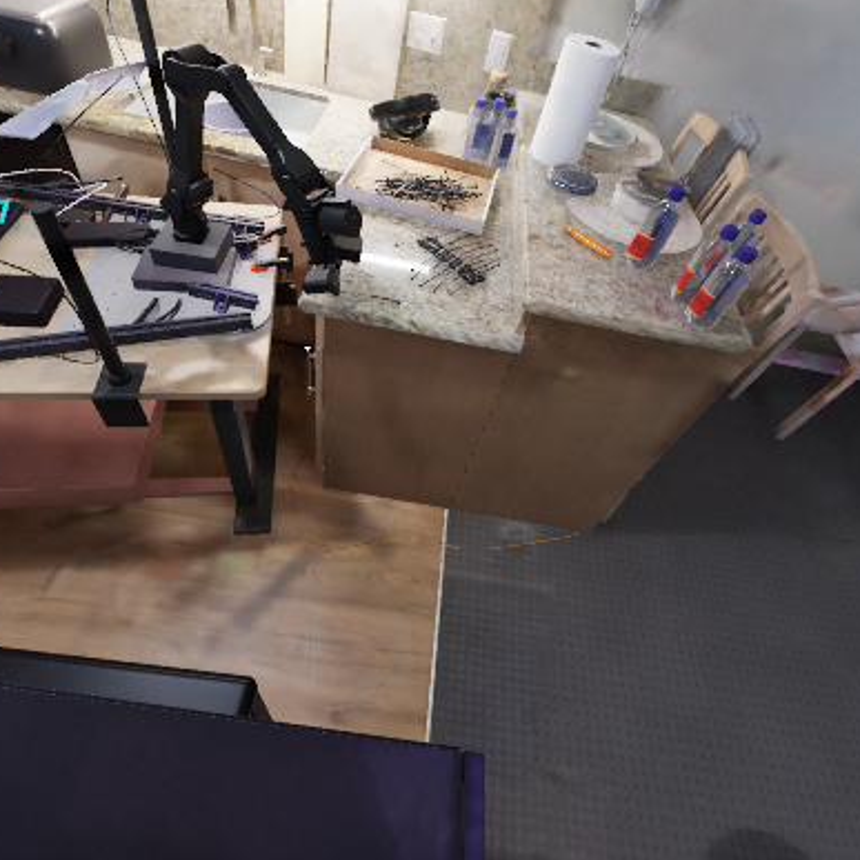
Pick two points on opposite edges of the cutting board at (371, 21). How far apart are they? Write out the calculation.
Real size ≈ 23.7 cm
Edge pixels: (331, 16), (404, 26)
Apparent size = sqrt((404 - 331)^2 + (26 - 16)^2) = 74 px
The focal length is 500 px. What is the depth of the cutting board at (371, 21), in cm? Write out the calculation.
Depth = focal length * real size / apparent size = 500 * 23.7 / 74 = 160.1 cm
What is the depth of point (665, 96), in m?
1.77
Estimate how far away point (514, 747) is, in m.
1.37
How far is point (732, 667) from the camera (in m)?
1.61
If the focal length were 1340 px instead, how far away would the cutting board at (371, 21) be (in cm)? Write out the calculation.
Depth = focal length * real size / apparent size = 1340 * 23.7 / 74 = 429.2 cm
